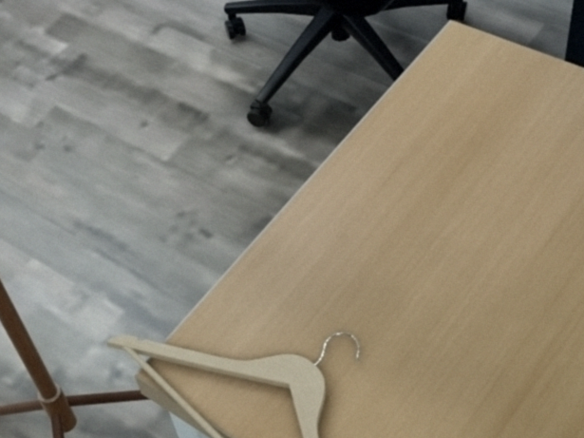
The distance separating the spot at 109,309 and the light wooden clothes hanger at 308,381 is roughly 1.13 m.
The distance separating the spot at 299,109 and the spot at 141,372 is roughly 1.44 m.
The distance separating the spot at 304,341 and the spot at 175,157 is roughly 1.35 m.
The distance separating the spot at 56,312 and the spot at 363,102 is roughly 0.95 m.
From the camera's viewpoint, the closer of the light wooden clothes hanger at 308,381 and the spot at 109,309 is the light wooden clothes hanger at 308,381.
Measured from the camera, the spot at 304,341 is 1.39 m away.
